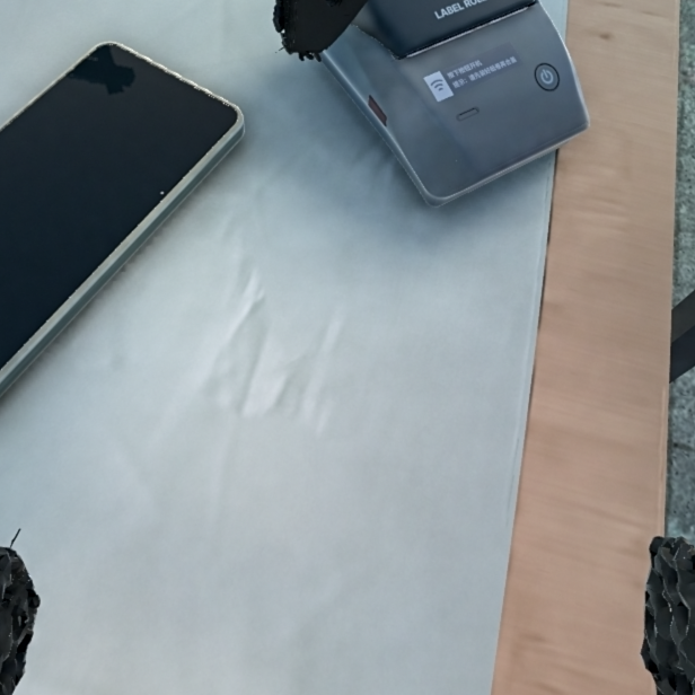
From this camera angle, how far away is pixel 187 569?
20.1 cm

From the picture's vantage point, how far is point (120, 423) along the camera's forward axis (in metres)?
0.22

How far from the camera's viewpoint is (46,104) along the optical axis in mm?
261

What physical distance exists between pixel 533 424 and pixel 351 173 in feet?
0.42

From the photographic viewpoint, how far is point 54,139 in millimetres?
254

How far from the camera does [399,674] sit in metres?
0.19

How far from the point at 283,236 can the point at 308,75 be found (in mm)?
90

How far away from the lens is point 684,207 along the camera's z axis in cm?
93.3

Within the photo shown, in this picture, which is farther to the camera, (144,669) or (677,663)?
(144,669)

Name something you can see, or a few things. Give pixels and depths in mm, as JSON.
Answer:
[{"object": "black phone", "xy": [117, 131], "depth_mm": 258}]

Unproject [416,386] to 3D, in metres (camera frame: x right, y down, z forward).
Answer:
(0.026, 0.014, 0.232)

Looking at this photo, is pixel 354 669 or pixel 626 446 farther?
pixel 626 446

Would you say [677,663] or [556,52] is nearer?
[677,663]

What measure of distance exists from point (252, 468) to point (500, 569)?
8.9 centimetres

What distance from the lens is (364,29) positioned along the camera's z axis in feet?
0.79

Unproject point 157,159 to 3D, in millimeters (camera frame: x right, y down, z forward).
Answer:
(-76, -76, 253)

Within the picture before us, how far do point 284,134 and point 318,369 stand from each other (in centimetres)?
11.2

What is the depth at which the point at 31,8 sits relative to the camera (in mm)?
299
